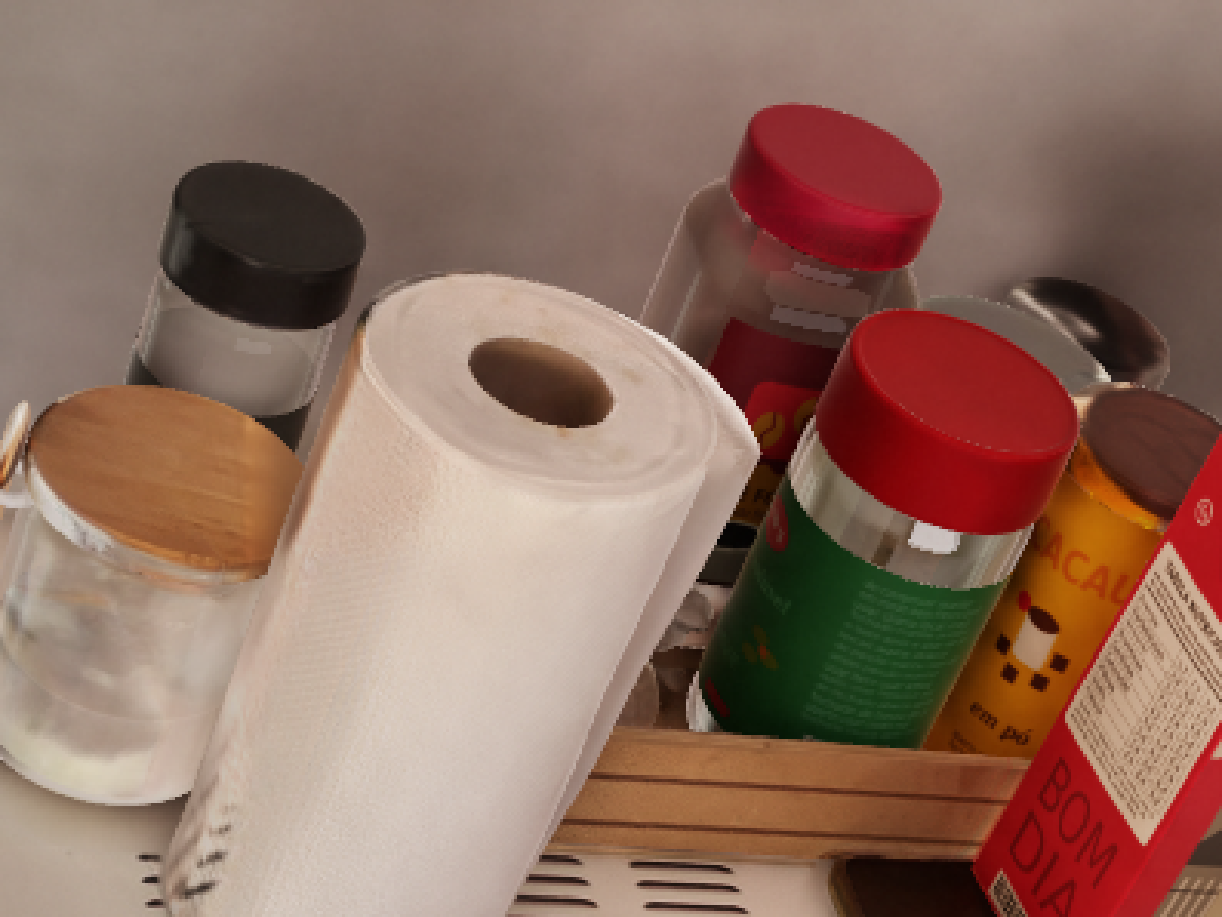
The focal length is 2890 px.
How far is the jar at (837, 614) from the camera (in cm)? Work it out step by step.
Actual size ≈ 8.2 cm
Edge pixels: (742, 567), (960, 675)
Size in pixels = √((960 - 742)² + (675 - 567)²) = 243 px
Distance = focal length × actual size / size in pixels = 2890 × 8.2 / 243 = 97.5 cm
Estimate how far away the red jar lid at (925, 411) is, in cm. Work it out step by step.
Actual size ≈ 8.1 cm
Edge pixels: (834, 366), (1058, 478)
Size in pixels = √((1058 - 834)² + (478 - 366)²) = 250 px
Distance = focal length × actual size / size in pixels = 2890 × 8.1 / 250 = 93.6 cm
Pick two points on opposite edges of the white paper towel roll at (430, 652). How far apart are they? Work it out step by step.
Actual size ≈ 11.4 cm
Edge pixels: (268, 571), (606, 740)
Size in pixels = √((606 - 268)² + (740 - 571)²) = 378 px
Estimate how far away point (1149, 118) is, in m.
1.162
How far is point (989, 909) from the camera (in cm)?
98.9
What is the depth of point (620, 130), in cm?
109.1
